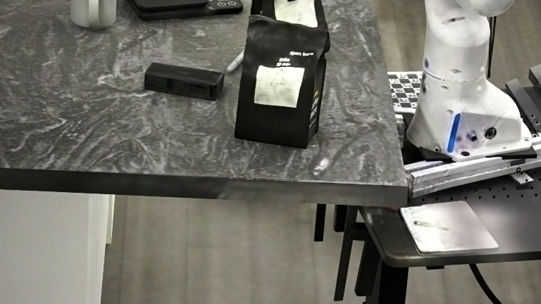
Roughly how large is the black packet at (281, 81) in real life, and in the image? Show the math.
True span ≈ 20.2 cm
Opposite edges: (274, 144), (289, 22)
Apparent span = sqrt((289 - 274)^2 + (144 - 22)^2) = 123 px
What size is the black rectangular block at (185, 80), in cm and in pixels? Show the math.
True span ≈ 13.0 cm
Opposite edges: (144, 74), (222, 87)
Apparent span = sqrt((222 - 144)^2 + (87 - 74)^2) = 79 px
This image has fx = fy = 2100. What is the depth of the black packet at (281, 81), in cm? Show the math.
Depth = focal length * true span / apparent span = 2100 * 20.2 / 123 = 344.9 cm
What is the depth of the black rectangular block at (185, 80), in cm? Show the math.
Depth = focal length * true span / apparent span = 2100 * 13.0 / 79 = 345.6 cm
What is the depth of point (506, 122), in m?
3.73
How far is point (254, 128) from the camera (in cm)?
333.0
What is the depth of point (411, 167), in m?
3.68
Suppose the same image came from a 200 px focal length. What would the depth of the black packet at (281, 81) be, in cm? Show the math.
Depth = focal length * true span / apparent span = 200 * 20.2 / 123 = 32.8 cm
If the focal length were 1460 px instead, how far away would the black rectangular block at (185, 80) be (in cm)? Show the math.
Depth = focal length * true span / apparent span = 1460 * 13.0 / 79 = 240.3 cm
